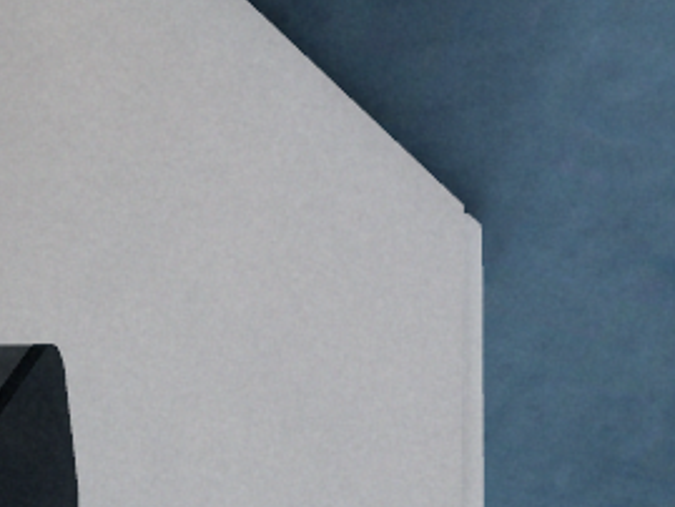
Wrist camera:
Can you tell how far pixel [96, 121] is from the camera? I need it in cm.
27.1
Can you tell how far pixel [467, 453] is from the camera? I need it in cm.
32.0
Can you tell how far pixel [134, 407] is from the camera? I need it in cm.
24.5
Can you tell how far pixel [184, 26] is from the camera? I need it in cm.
30.8
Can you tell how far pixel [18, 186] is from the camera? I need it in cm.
24.8
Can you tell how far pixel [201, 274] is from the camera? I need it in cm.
27.5
